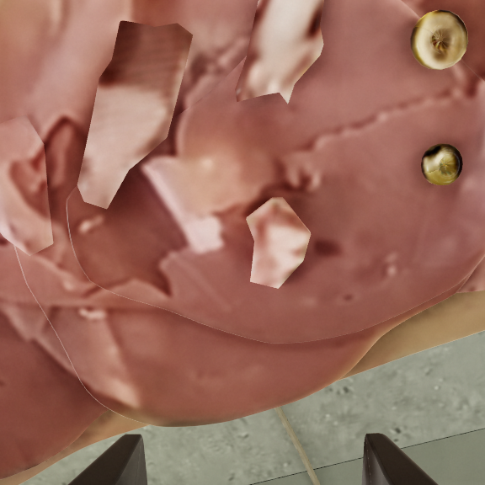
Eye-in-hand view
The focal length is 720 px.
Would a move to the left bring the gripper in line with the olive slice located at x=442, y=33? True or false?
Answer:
false
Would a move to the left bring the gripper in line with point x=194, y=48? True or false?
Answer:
true
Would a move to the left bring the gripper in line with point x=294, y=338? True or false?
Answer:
false
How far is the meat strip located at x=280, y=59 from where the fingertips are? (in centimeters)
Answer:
11 centimeters
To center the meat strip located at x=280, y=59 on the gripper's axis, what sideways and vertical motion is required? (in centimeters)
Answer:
right 1 centimeter / up 4 centimeters
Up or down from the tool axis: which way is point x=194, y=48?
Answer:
up
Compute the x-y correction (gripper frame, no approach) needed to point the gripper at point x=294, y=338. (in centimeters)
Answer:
right 1 centimeter and down 4 centimeters
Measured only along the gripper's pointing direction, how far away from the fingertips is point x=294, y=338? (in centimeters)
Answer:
10 centimeters
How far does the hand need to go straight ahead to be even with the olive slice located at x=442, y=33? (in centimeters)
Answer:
10 centimeters
